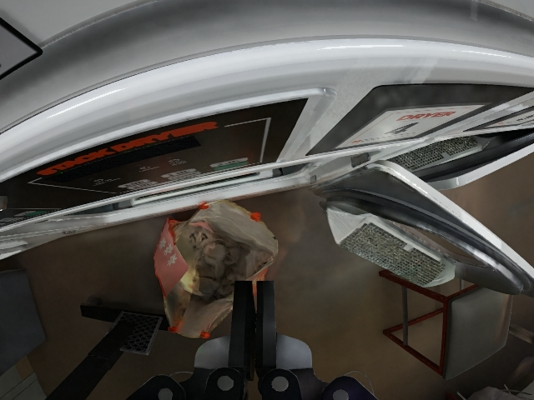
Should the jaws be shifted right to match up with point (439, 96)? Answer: Yes
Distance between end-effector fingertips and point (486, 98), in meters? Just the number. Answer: 0.16
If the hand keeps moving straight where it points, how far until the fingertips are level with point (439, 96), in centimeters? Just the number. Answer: 4
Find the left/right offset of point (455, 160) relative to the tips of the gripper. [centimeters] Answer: right: 33
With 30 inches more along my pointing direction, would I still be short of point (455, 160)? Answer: No
